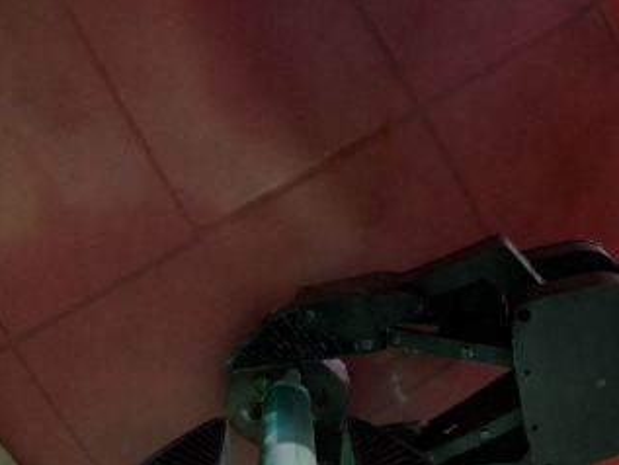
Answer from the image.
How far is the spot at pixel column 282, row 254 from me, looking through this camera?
About 22.8 cm
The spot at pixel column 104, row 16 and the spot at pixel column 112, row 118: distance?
About 5.1 cm
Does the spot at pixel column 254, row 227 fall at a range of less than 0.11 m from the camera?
No
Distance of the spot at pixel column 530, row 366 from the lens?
About 15.2 cm
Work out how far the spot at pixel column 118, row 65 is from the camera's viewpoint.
About 21.1 cm
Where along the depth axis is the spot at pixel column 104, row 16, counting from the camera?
About 20.7 cm
